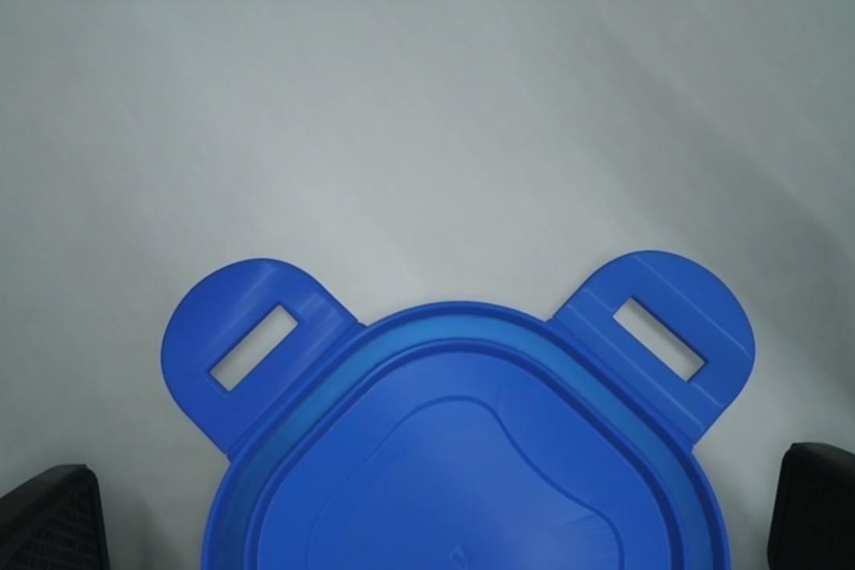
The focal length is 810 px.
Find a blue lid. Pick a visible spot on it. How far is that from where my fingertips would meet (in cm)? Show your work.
Where the fingertips would meet: pixel (437, 508), depth ≈ 12.0 cm
Blue lid: pixel (469, 426), depth ≈ 14.4 cm
Ahead = object depth − fingertip depth = 14.4 − 12.0 = 2.4 cm
Right of the fingertips ≈ 0.7 cm
Down from the fingertips ≈ -0.8 cm
Total distance = √(ahead² + right² + down²) = √(2.4² + 0.7² + (-0.8)²) = 2.6 cm
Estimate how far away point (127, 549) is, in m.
0.143
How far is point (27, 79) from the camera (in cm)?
16.6
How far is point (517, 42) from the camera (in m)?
0.168
